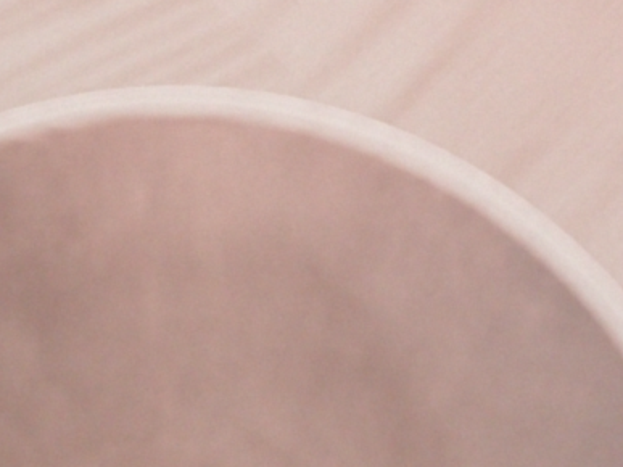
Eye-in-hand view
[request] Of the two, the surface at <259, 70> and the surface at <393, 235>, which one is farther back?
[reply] The surface at <259, 70>.
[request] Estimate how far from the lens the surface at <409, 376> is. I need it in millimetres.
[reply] 102 mm.
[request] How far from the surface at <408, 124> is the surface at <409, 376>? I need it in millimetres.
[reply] 133 mm.
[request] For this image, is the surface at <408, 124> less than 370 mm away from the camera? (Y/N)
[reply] Y.
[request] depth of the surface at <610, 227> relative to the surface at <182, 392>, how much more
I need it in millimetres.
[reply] 95 mm.
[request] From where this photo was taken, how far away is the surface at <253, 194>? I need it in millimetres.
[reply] 88 mm.
